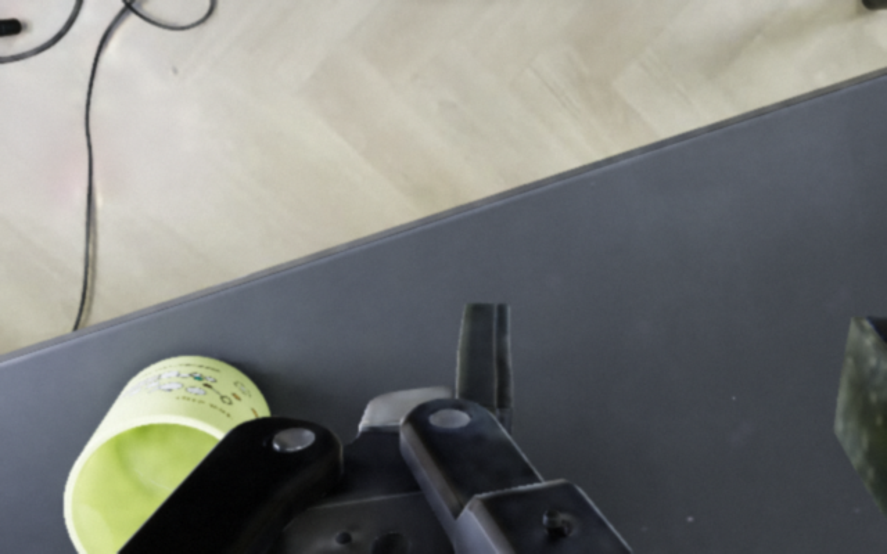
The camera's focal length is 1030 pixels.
1. sideways + vertical offset from gripper axis to the spot at pixel x=747, y=464
Right 116 mm, then down 236 mm
2. Does the spot at pixel x=428, y=337 sit on the left-hand side of the gripper in this picture?
Yes
3. With respect to the gripper, is the spot at pixel x=150, y=328 located on the left or on the right?
Left
4. What distance along the pointing axis separates the jaws from the spot at pixel x=747, y=464?
361 mm
5. Quick check: fingertips to the spot at pixel x=428, y=337, along the approach axis, how far?
344 mm
6. What is the forward (approach-axis) distance from the jaw tips to the spot at pixel x=150, y=328?
322 mm
